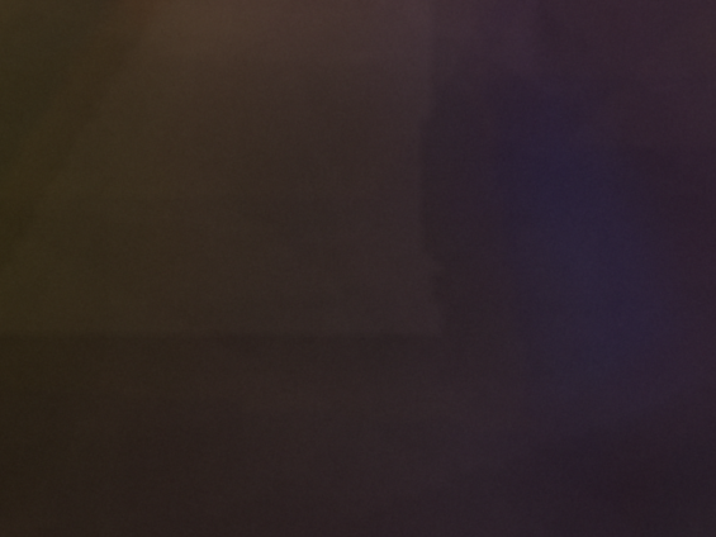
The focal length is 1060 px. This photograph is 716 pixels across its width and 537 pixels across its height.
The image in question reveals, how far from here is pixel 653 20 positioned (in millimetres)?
85

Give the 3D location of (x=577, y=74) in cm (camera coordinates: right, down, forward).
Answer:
(1.8, -1.6, 8.5)

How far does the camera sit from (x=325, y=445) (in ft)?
0.266

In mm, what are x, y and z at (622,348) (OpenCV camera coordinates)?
(21, 6, 82)

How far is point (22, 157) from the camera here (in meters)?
0.084

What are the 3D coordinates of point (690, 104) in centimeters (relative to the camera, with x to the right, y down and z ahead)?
(2.7, -1.3, 8.4)

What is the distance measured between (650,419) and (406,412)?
1.9 cm

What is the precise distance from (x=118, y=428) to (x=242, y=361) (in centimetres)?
1.1

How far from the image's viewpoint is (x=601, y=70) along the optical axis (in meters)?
0.085

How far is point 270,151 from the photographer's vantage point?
84 millimetres

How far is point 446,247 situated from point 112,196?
0.027 meters

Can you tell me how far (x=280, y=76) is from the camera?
3.34 inches

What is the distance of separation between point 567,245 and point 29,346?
0.140ft

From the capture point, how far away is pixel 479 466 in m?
0.081

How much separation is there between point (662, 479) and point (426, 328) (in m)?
0.021

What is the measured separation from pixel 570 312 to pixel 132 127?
37 mm

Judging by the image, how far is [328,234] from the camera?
0.083 m

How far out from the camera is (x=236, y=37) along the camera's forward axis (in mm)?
85
